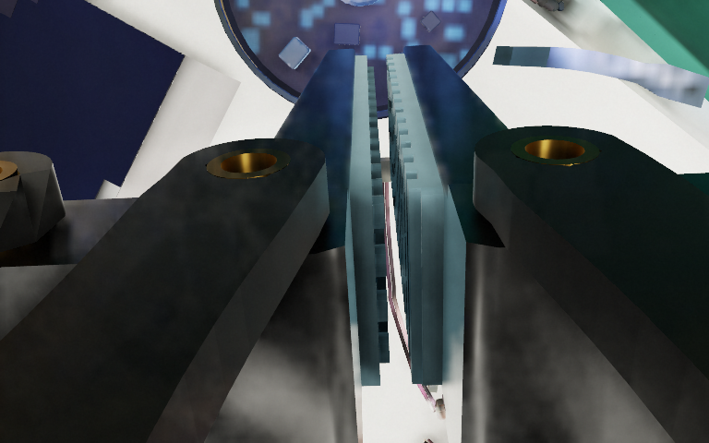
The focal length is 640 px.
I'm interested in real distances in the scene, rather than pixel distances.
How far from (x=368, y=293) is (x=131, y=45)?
0.709 feet

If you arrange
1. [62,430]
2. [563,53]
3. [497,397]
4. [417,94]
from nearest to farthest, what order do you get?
[62,430], [497,397], [417,94], [563,53]

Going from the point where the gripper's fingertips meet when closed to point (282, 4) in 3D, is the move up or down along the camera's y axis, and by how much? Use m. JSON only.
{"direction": "up", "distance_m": 0.031}

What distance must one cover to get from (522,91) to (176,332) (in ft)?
0.817

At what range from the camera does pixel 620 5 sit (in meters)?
0.265

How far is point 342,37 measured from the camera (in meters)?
0.143

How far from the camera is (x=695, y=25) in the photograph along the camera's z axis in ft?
0.874

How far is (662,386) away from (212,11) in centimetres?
25.4

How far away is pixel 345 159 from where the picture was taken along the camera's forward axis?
0.202 feet

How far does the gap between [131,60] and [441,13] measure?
14.8 centimetres

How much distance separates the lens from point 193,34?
25.6cm

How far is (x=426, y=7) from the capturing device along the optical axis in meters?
0.142

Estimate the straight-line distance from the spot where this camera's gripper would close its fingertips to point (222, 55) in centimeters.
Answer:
16.4

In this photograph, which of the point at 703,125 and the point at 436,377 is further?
the point at 703,125

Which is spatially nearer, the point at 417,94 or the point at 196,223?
the point at 196,223

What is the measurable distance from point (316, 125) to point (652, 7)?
244mm

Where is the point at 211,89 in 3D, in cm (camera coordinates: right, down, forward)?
(-5.7, -5.3, 25.6)

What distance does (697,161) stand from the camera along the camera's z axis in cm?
26.3

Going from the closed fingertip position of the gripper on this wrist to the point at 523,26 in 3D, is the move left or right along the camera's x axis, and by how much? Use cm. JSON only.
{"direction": "right", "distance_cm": 6.2}

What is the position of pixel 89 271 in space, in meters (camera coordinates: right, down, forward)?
(-0.014, 0.003, 0.033)

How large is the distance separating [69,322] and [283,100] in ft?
0.786

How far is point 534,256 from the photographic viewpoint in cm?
3.7

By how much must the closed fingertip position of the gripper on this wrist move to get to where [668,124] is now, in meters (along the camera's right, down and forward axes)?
(0.122, -0.022, 0.148)

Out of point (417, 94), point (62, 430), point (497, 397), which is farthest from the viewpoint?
point (417, 94)

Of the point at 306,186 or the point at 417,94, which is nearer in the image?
the point at 306,186

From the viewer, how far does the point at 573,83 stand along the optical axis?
0.257 m

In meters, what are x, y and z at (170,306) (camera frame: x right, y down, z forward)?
(-0.008, 0.004, 0.030)
